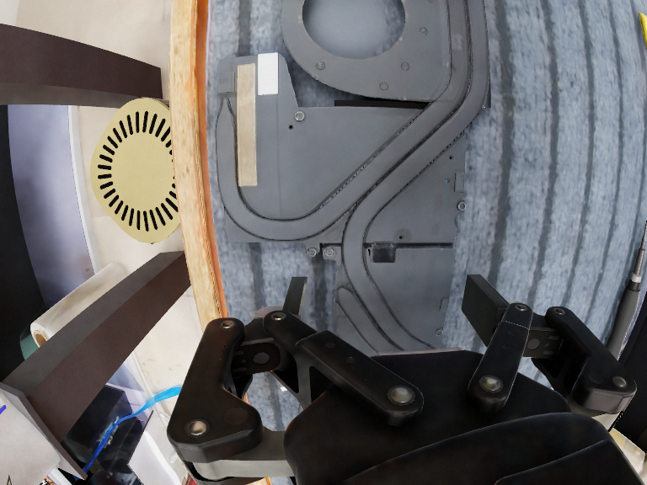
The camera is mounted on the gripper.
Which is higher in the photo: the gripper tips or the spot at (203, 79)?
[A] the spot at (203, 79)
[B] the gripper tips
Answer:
[A]
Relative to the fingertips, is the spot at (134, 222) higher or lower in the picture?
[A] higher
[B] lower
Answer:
[A]
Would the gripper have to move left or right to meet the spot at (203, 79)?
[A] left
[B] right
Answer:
[A]
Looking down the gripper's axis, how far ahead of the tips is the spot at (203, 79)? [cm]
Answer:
2.2 cm
